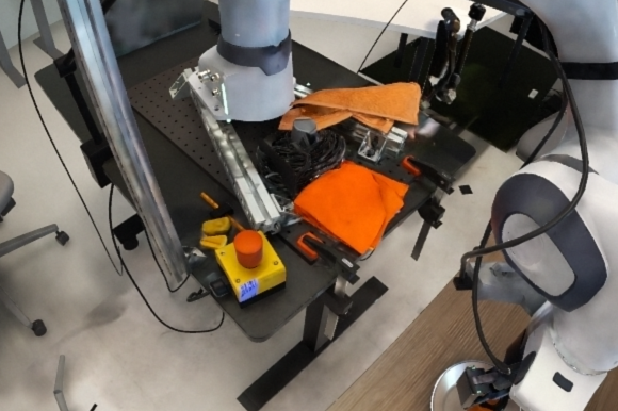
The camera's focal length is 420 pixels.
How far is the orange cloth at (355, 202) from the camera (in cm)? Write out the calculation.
Real size ≈ 13.6 cm
Edges: (316, 179), (387, 221)
Size in the image = √((387 − 316)² + (221 − 179)²) = 82 px
Distance = focal length × real size ÷ size in the image = 420 × 13.6 ÷ 82 = 69.7 cm
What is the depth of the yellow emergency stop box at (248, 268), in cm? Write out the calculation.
Real size ≈ 10.1 cm
Edges: (213, 291), (275, 252)
Size in the image = √((275 − 213)² + (291 − 252)²) = 73 px
Distance = focal length × real size ÷ size in the image = 420 × 10.1 ÷ 73 = 58.1 cm
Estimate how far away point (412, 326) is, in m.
0.598
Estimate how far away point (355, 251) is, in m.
0.655
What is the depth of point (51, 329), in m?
1.239
